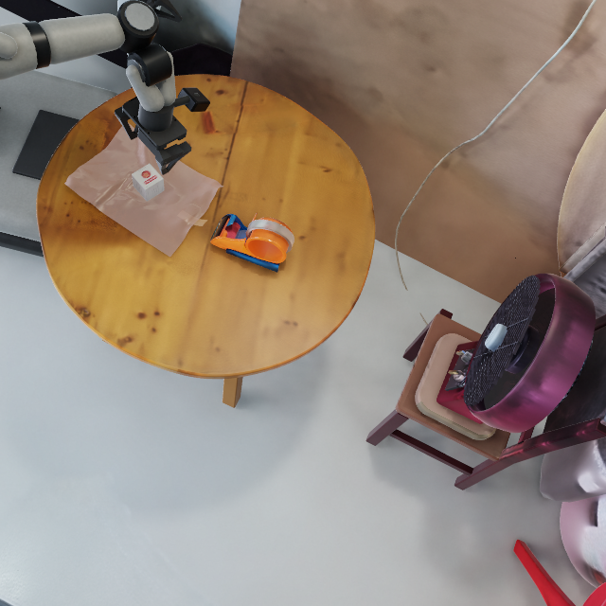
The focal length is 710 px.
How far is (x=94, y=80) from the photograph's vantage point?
7.052ft

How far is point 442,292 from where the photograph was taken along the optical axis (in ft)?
6.75

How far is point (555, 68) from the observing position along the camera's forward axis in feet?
4.67

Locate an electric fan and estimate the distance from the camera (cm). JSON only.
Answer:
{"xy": [490, 377], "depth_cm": 127.3}

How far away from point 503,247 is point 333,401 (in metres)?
0.60

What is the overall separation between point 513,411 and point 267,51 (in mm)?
1022

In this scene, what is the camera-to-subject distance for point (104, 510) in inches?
66.52

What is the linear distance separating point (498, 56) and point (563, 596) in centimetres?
116.0

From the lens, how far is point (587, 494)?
166.2 centimetres

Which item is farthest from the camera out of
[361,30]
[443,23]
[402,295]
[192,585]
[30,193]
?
[402,295]

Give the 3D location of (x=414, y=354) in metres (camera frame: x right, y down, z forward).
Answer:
(0.297, 0.138, 1.909)

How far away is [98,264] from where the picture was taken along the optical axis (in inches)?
52.43

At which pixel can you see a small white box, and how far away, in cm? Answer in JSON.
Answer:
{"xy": [147, 176], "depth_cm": 136.9}

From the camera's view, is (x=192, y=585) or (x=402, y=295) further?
(x=402, y=295)

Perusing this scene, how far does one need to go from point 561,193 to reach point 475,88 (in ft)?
1.09

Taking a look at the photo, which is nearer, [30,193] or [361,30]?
[361,30]

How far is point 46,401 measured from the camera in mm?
1766

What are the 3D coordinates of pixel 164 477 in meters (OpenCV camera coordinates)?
(-0.338, 0.425, 1.740)

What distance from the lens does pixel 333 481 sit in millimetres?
1799
